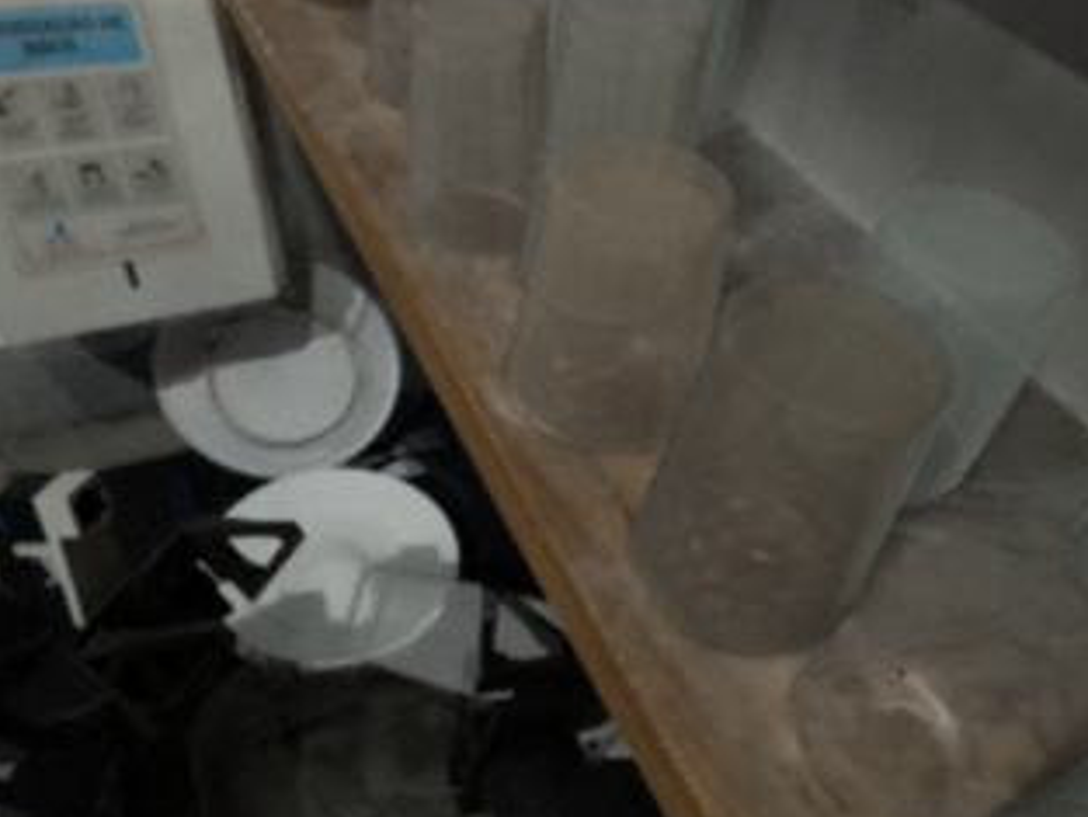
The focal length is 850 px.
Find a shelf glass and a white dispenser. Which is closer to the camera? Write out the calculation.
Shelf glass: at (599, 297), depth ~ 31.9 cm
White dispenser: at (99, 106), depth ~ 66.1 cm
Depths: 31.9 < 66.1
Closer: shelf glass
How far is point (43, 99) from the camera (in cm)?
64.0
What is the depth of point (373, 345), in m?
1.032
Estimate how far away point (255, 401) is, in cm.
99.6
